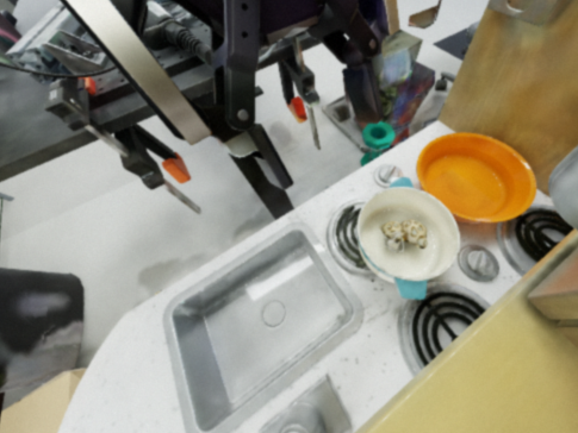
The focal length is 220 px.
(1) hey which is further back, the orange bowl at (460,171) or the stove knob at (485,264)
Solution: Of the pair the orange bowl at (460,171) and the stove knob at (485,264), the one farther out is the orange bowl.
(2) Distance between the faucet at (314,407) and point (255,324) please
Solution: A straight line from the faucet at (314,407) to point (255,324) would be 0.166m long.
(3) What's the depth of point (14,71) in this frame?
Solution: The camera is separated from point (14,71) by 0.407m.
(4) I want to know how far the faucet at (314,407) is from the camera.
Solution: The faucet at (314,407) sits 0.270m from the camera.
